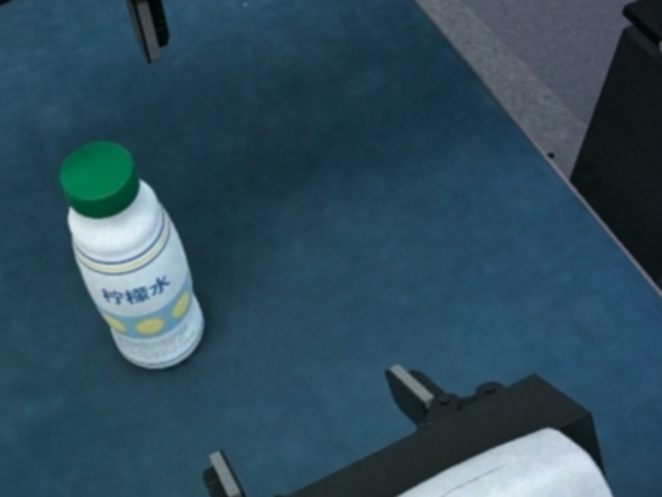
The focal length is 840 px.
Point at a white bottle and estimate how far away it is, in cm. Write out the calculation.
Pixel: (145, 284)
Opposite edges: (91, 297), (186, 261)
Apparent span = sqrt((186 - 91)**2 + (297 - 261)**2) = 102 px
Real span ~ 6.3 cm
Distance = focal length * real span / apparent span = 840 * 6.3 / 102 = 51.9 cm
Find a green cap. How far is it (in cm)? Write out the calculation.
Pixel: (93, 178)
Opposite edges: (63, 192), (135, 168)
Apparent span = sqrt((135 - 63)**2 + (192 - 168)**2) = 76 px
Real span ~ 4.1 cm
Distance = focal length * real span / apparent span = 840 * 4.1 / 76 = 45.3 cm
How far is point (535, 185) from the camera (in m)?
0.637
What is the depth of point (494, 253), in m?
0.610
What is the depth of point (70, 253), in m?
0.661
